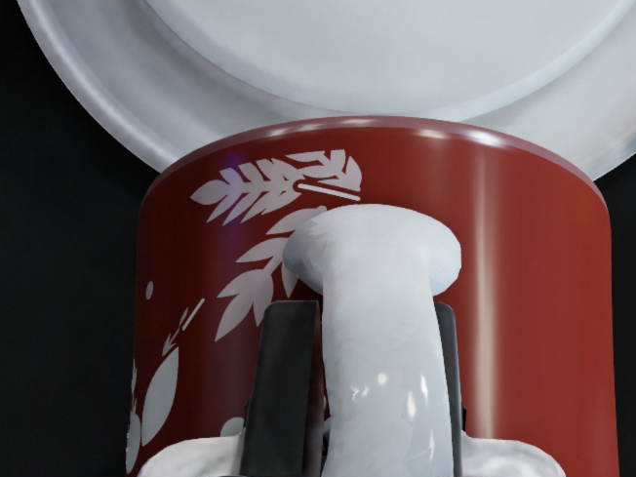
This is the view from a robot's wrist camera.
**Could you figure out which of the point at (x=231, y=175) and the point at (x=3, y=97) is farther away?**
point at (x=3, y=97)

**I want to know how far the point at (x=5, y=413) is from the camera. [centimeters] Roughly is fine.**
28

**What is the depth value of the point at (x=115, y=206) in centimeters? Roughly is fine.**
28

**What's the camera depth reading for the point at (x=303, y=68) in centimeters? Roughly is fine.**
27

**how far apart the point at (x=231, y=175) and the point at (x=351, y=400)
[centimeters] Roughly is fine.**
7

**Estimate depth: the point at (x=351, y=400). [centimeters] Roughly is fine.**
12

